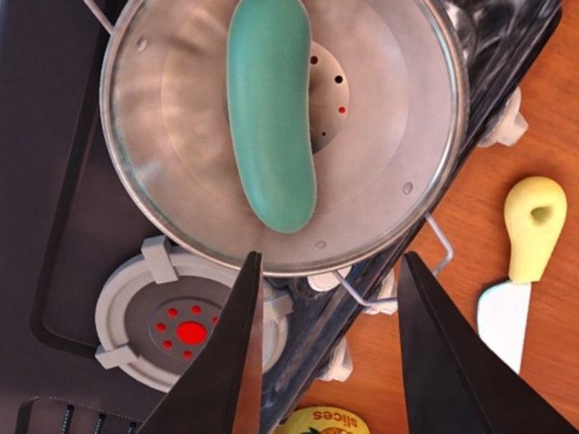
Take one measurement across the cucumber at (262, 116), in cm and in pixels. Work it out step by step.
True size: about 2.2 cm
Opposite edges: (229, 117), (308, 115)
Size in the image = sqrt((308 - 229)^2 + (117 - 115)^2) = 79 px
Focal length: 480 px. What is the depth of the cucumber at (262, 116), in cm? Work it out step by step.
Depth = focal length * true size / size in the image = 480 * 2.2 / 79 = 13.4 cm
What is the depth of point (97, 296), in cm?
20.3
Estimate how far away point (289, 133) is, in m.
0.13
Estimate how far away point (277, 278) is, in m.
0.20
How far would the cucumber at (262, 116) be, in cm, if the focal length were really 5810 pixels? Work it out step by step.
Depth = focal length * true size / size in the image = 5810 * 2.2 / 79 = 161.8 cm
